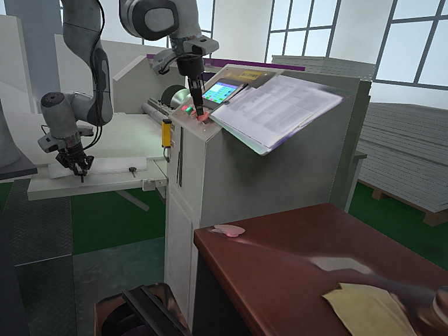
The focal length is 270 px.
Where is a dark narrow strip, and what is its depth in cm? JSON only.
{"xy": [181, 158], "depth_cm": 100.6}
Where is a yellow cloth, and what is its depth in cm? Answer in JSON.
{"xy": [387, 317], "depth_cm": 63.6}
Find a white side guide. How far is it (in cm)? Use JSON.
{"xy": [123, 164], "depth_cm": 120.7}
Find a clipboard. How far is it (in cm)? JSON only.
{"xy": [267, 112], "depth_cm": 73.9}
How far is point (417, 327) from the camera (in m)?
0.621
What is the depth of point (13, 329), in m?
0.625
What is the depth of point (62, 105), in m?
0.863
